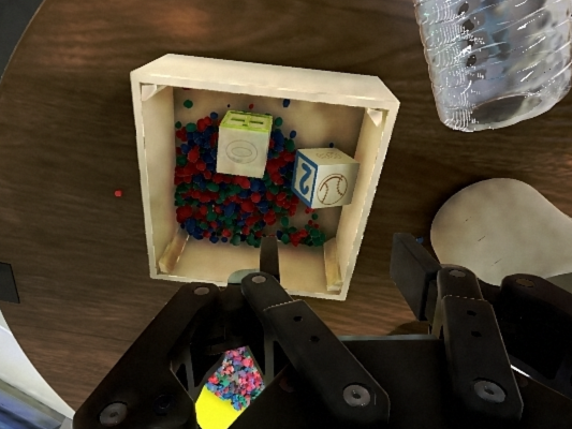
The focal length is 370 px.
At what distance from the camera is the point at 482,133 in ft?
0.835

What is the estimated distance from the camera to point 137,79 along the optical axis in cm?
18.3

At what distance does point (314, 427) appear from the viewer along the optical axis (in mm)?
73

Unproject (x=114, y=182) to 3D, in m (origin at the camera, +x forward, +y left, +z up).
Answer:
(0.282, 0.132, 0.024)

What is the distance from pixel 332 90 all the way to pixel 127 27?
0.446 ft

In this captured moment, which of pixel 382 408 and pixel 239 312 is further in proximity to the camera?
pixel 239 312

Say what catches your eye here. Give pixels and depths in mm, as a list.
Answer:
- toy block [242, 160]: 223 mm
- small wooden block [323, 166]: 222 mm

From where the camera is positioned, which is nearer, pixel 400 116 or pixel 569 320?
pixel 569 320

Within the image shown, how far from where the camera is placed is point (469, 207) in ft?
0.815

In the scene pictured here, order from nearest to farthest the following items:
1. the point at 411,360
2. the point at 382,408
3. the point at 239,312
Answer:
the point at 382,408 → the point at 411,360 → the point at 239,312

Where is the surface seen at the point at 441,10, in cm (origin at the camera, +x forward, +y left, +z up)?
(17.4, -6.9, 9.1)

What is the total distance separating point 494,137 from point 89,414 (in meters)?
0.271

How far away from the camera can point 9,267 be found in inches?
12.86

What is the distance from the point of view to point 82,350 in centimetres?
38.4

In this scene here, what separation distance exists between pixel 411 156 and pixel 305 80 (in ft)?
0.335

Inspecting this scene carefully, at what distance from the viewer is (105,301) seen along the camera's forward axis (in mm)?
346

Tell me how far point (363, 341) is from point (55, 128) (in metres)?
0.264

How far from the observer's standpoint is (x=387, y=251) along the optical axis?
1.002ft
